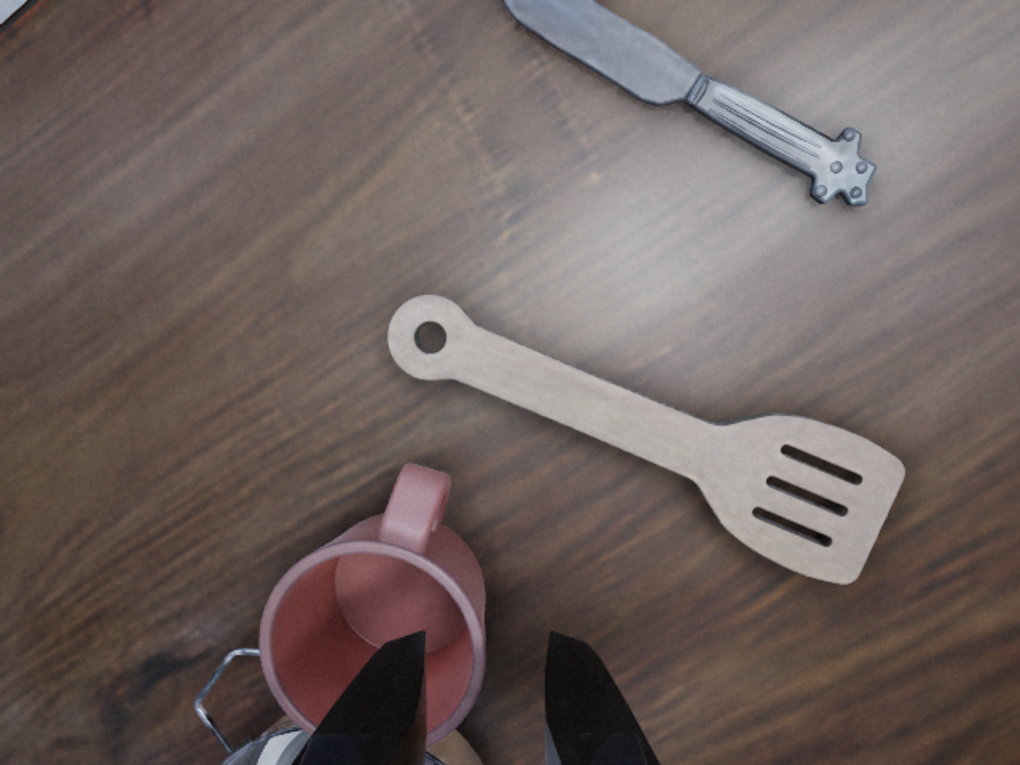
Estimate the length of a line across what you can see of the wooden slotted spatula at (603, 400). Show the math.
True span ≈ 15.2 cm
Opposite edges: (400, 306), (881, 528)
Apparent span = √((881 - 400)² + (528 - 306)²) = 530 px
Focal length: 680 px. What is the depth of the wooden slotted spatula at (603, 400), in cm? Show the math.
Depth = focal length × true span / apparent span = 680 × 15.2 / 530 = 19.5 cm
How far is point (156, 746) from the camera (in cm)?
23.2
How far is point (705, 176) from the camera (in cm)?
19.2
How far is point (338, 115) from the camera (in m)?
0.20
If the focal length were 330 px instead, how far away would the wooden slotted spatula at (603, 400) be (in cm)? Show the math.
Depth = focal length × true span / apparent span = 330 × 15.2 / 530 = 9.5 cm
